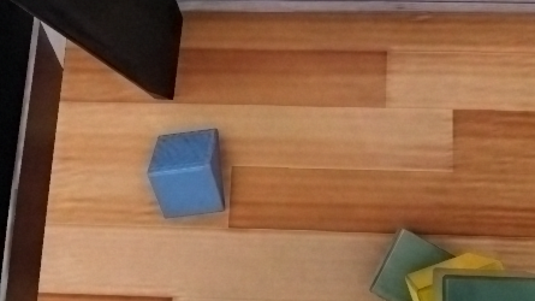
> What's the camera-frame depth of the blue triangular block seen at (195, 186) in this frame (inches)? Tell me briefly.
I'd estimate 11.0 inches.
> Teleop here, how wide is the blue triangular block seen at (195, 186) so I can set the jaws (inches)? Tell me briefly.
About 1.3 inches across.
